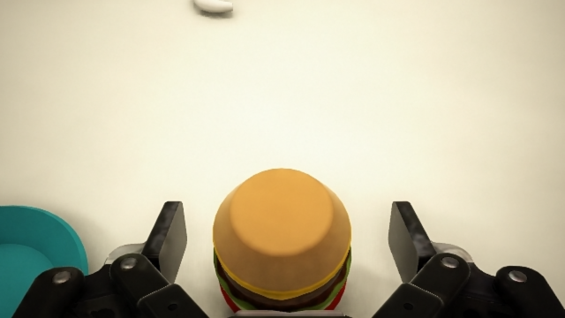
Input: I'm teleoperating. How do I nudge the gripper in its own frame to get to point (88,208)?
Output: 100 mm to the left, then 15 mm down, then 21 mm forward
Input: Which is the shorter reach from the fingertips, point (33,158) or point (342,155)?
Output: point (342,155)
